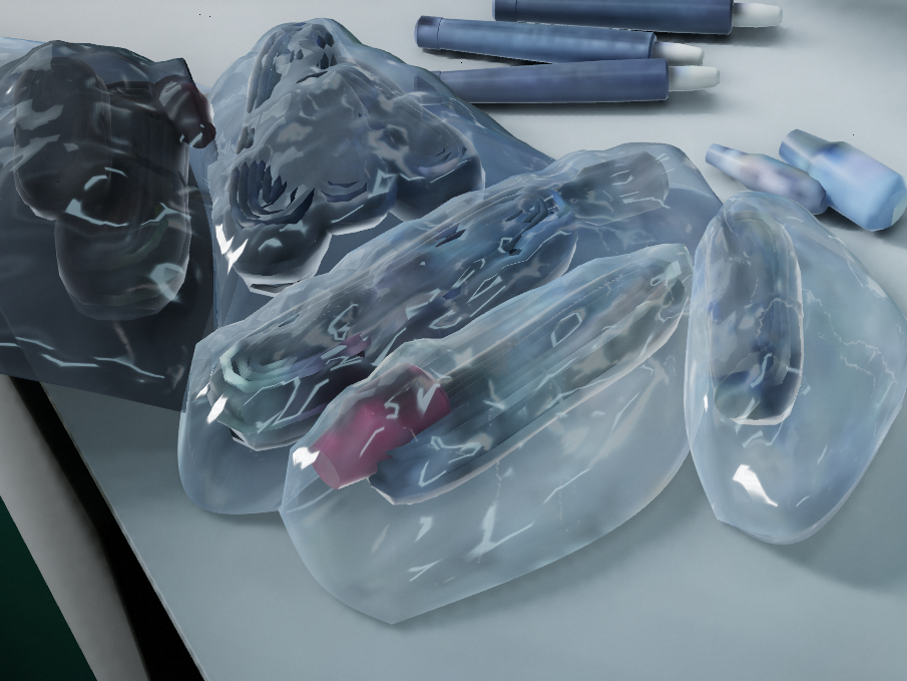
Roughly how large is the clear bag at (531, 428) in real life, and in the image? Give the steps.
Physical size ≈ 14.4 cm
Opposite edges: (289, 535), (690, 358)
Apparent size = √((690 - 289)² + (535 - 358)²) = 438 px
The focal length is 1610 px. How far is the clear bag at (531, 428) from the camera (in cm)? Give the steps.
Distance from the camera = focal length · physical size / apparent size = 1610 · 14.4 / 438 = 52.9 cm
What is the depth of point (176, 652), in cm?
59.2
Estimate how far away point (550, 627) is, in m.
0.484
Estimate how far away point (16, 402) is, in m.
0.603
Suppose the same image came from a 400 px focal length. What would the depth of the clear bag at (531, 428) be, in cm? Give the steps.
Distance from the camera = focal length · physical size / apparent size = 400 · 14.4 / 438 = 13.2 cm
